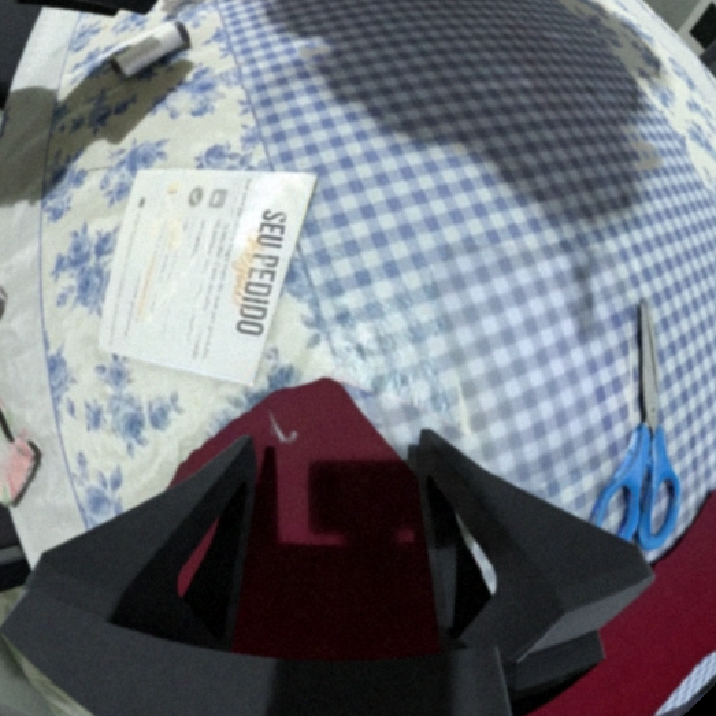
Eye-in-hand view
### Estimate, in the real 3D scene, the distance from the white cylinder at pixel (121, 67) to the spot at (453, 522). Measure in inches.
12.2 in.

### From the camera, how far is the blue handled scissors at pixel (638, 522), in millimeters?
148 mm.

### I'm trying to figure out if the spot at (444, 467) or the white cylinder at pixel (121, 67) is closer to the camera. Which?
The spot at (444, 467).

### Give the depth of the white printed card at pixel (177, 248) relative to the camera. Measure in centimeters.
15.5 cm.

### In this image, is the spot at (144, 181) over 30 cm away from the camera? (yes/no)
No.

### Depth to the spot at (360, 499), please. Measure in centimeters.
13.7 cm.

